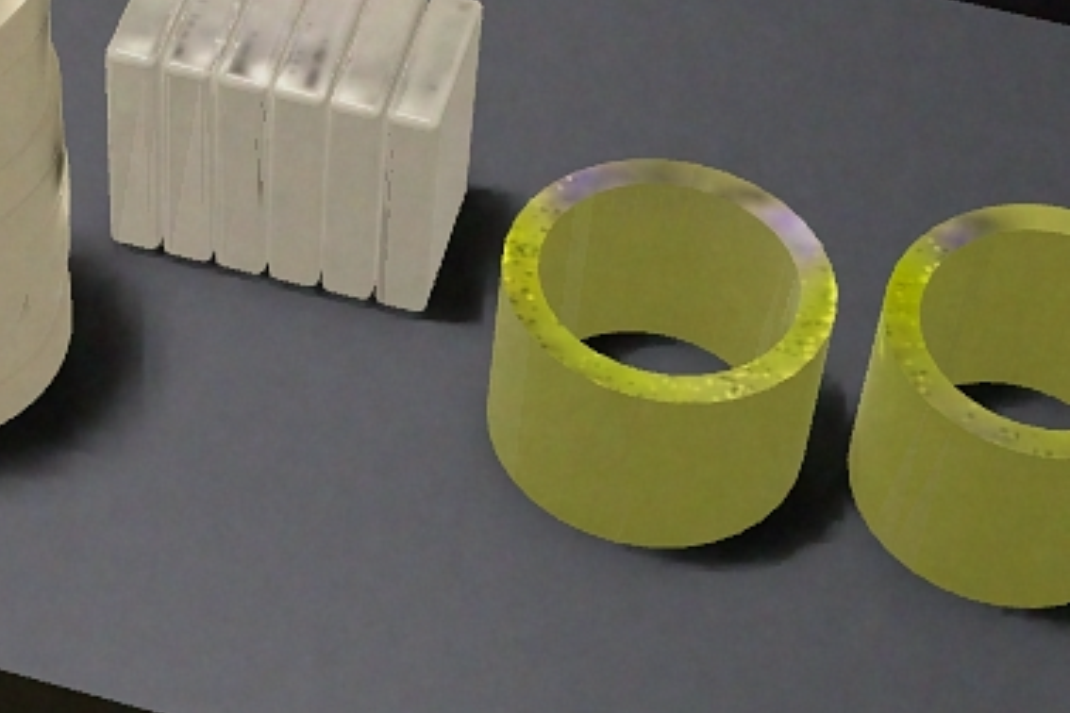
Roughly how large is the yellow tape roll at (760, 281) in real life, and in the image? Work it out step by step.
Physical span ≈ 11.4 cm
Opposite edges: (639, 545), (682, 161)
Span in pixels = √((682 − 639)² + (545 − 161)²) = 386 px
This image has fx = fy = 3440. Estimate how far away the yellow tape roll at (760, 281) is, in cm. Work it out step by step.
Depth = focal length × physical span / span in pixels = 3440 × 11.4 / 386 = 101.6 cm
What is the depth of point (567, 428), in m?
0.99
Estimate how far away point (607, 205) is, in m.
1.02
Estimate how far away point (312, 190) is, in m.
1.04
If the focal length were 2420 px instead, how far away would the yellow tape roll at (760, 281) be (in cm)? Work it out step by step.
Depth = focal length × physical span / span in pixels = 2420 × 11.4 / 386 = 71.5 cm
